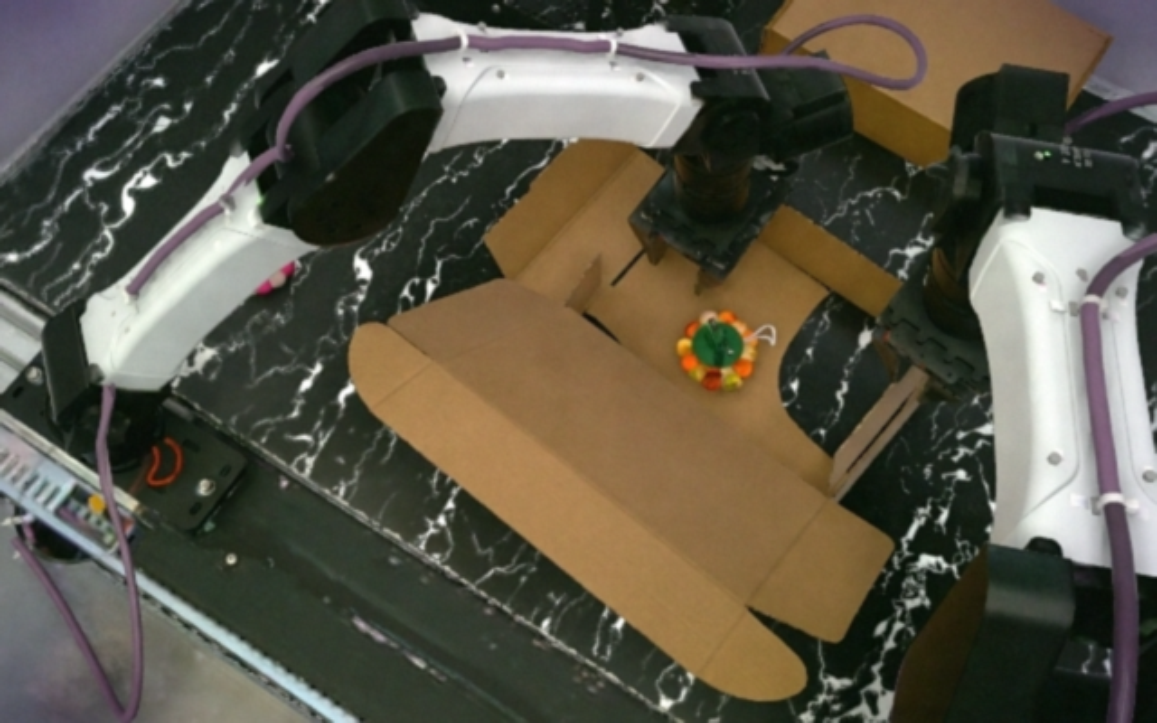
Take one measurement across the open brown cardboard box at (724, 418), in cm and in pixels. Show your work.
Physical size: about 40.7 cm
Edge pixels: (490, 229), (891, 554)
Size in the image = sqrt((891 - 490)^2 + (554 - 229)^2) = 516 px
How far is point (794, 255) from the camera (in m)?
0.959
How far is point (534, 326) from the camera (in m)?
0.830
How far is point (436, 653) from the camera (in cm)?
82.5
